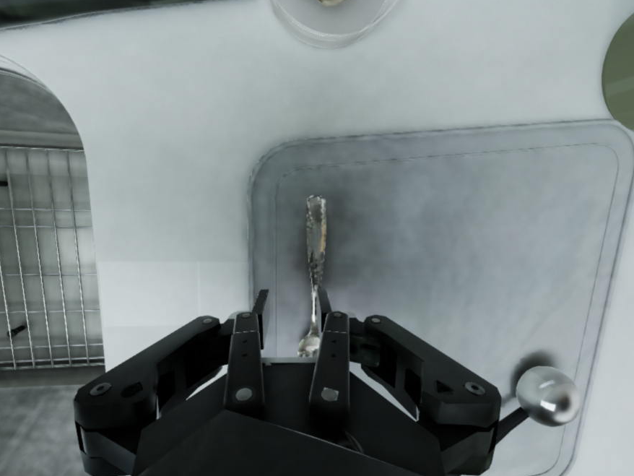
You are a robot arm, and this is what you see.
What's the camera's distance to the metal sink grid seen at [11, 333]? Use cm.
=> 36.9 cm
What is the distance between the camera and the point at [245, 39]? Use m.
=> 0.179 m
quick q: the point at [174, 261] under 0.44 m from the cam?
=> Yep
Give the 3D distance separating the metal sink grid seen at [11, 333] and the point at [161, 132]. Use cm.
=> 47.6 cm
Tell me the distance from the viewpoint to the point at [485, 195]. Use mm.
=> 236 mm
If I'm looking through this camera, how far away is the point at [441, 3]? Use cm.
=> 20.3 cm
